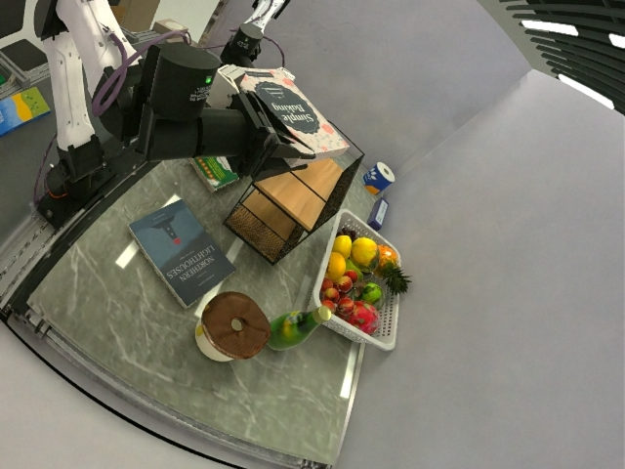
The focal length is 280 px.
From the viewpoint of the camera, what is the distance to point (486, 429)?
0.306m

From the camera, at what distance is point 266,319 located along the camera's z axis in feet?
1.574

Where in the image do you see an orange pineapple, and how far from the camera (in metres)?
[398, 283], 0.702 metres

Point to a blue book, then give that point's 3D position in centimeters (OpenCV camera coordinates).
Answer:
(183, 234), at (-27.5, 0.1, 55.7)

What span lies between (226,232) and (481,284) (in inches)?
23.18

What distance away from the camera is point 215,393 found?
17.56 inches

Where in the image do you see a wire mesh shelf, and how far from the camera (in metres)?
(281, 228), 0.745 metres

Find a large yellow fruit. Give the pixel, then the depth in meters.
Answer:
(363,249), 0.720 meters

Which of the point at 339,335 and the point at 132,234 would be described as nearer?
the point at 132,234

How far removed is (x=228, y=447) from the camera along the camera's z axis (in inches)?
16.06

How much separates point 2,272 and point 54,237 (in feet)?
0.440

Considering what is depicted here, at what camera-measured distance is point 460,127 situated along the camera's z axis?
990 millimetres

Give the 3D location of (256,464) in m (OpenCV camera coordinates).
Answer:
(-0.112, 0.461, 0.426)

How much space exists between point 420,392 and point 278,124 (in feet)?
1.774

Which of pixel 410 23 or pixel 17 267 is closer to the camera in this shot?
pixel 17 267

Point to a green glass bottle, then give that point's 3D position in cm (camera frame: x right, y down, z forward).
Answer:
(282, 336), at (-5.6, 19.3, 50.7)

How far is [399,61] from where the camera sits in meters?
0.896

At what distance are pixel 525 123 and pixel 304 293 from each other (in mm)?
820

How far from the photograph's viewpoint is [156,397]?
38.0 centimetres

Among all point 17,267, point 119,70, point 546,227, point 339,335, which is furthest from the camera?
point 339,335

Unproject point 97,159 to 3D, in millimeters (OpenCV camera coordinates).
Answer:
(-382, -133, 387)

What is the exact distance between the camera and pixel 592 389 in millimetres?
200
